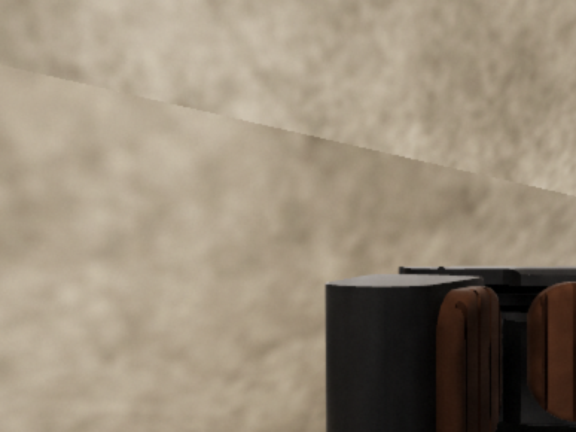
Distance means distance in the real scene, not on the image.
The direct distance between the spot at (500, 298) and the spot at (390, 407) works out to 3cm.
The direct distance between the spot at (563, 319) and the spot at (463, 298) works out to 2cm.
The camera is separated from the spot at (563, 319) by 6cm.
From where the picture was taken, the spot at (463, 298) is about 5cm away.
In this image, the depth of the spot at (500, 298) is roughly 7cm.
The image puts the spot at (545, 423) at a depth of 6cm.
